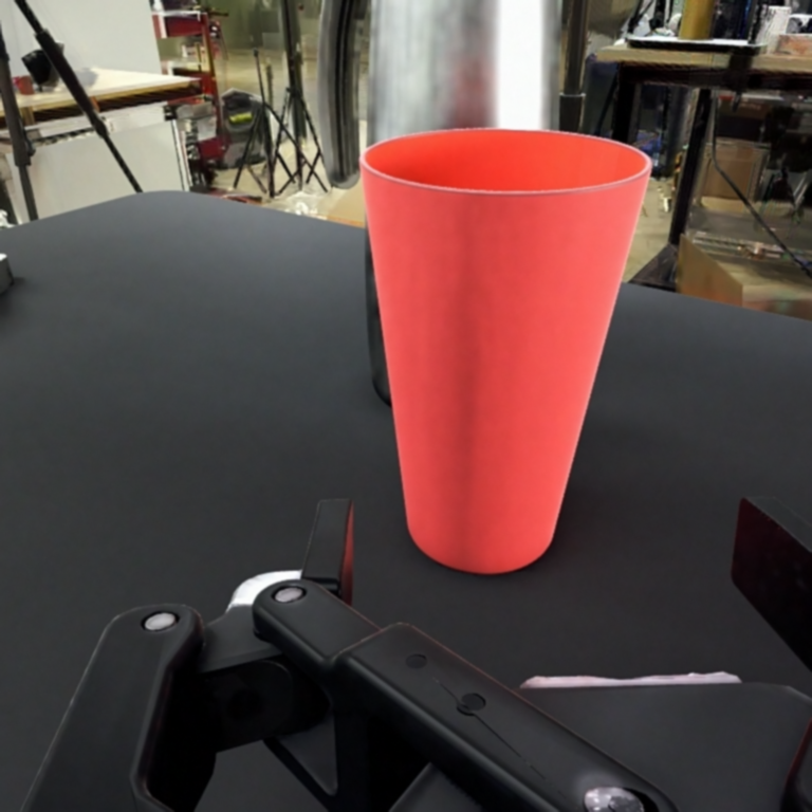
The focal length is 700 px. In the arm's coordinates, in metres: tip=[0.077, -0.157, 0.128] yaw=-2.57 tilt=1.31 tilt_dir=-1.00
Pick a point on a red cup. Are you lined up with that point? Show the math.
Red cup: at (490, 318)
Going straight down, the gripper lands at: (507, 725)
Error right in the image ≈ -0.006 m
Error up in the image ≈ 0.052 m
Image right, in the arm's axes = (cos(yaw), sin(yaw)) = (cos(-2.57), sin(-2.57)) = (-0.841, -0.541)
Image up, in the arm's axes = (-sin(yaw), cos(yaw)) = (0.541, -0.841)
Move = error right × image right + error up × image up = -0.006 × (-0.841, -0.541) + 0.052 × (0.541, -0.841) = (0.033, -0.040) m
Target = tip + move = (0.077, -0.157) + (0.033, -0.040) = (0.110, -0.197) m
Distance to move = √(0.033² + (-0.040)²) = 0.052 m
Lined up (within 0.02 m)? 0.052 ≥ 0.02, so no
